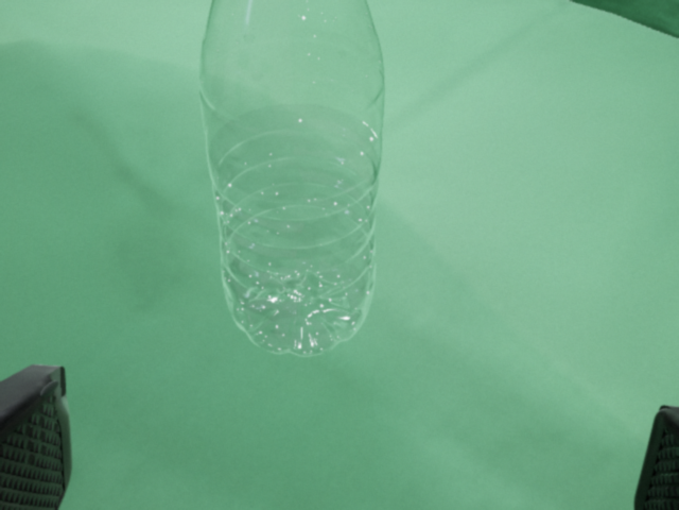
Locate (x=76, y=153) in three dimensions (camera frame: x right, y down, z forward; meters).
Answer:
(-0.137, -0.053, 0.402)

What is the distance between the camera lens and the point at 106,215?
36.5cm

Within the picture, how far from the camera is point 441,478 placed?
0.864 feet

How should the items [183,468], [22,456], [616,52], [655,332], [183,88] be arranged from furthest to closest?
[616,52]
[183,88]
[655,332]
[183,468]
[22,456]

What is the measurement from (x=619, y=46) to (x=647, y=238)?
188mm

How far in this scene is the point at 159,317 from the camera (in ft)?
1.04

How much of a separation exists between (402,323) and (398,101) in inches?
6.77

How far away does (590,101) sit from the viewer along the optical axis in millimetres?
444

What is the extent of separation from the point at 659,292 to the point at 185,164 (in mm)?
235

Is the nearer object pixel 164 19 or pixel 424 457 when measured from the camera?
pixel 424 457

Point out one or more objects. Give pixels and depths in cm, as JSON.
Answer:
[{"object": "clear water bottle", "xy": [292, 258], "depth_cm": 26.0}]

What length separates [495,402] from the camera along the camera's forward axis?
287mm

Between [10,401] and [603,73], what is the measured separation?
437mm

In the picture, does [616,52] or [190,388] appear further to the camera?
[616,52]

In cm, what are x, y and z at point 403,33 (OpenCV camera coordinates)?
(4.2, -14.5, 50.4)

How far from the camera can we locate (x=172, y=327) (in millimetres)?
313

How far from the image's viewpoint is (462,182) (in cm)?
38.7

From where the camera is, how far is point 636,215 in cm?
36.9
